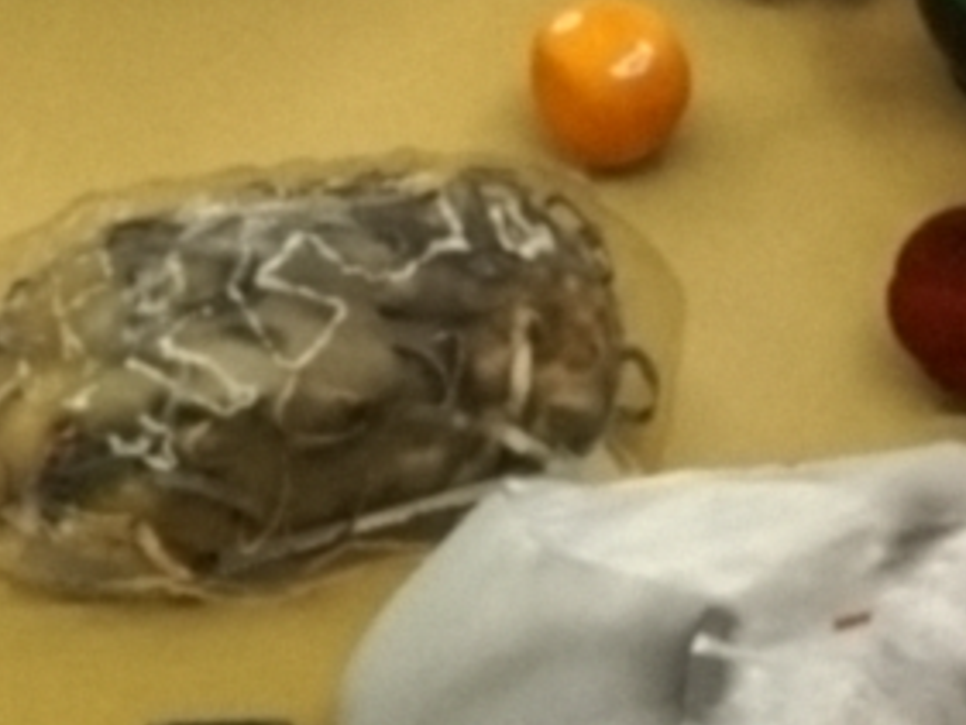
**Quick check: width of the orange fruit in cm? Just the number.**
7.0

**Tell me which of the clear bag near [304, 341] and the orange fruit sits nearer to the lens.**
clear bag

